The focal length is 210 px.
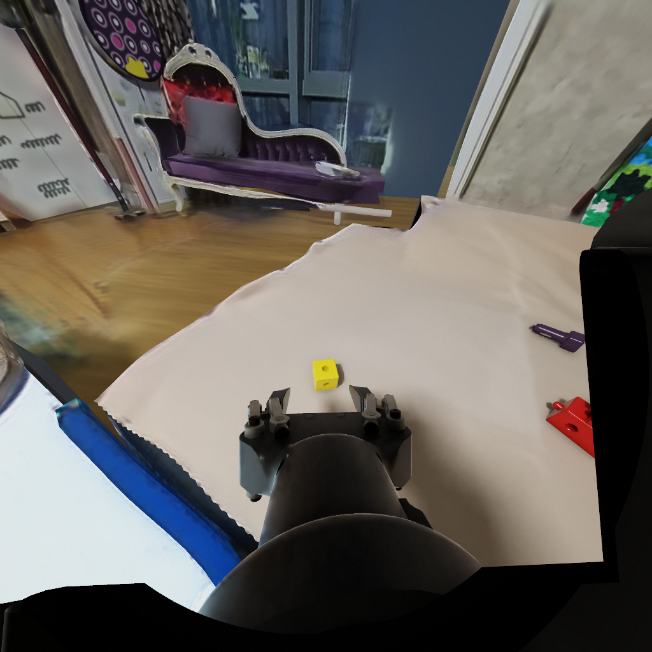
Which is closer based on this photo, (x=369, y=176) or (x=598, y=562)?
(x=598, y=562)

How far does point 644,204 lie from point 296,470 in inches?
3.39

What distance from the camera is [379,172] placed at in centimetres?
156.0

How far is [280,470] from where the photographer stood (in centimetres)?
8.2

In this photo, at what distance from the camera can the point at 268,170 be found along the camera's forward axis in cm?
134.6

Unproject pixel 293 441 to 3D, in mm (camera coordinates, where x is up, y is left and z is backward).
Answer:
(-57, 16, -104)

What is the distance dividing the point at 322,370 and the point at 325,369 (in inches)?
0.50

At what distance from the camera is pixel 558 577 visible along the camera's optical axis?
0.033 feet

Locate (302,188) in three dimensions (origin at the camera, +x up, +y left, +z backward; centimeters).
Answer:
(90.6, 15.8, -138.0)

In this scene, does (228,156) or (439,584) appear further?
(228,156)

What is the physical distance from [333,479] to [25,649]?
2.54 inches

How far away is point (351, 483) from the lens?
2.38 inches

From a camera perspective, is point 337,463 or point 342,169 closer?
point 337,463

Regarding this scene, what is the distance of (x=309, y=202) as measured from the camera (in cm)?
132.7

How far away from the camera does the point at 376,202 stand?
1.359 m

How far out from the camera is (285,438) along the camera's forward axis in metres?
0.107
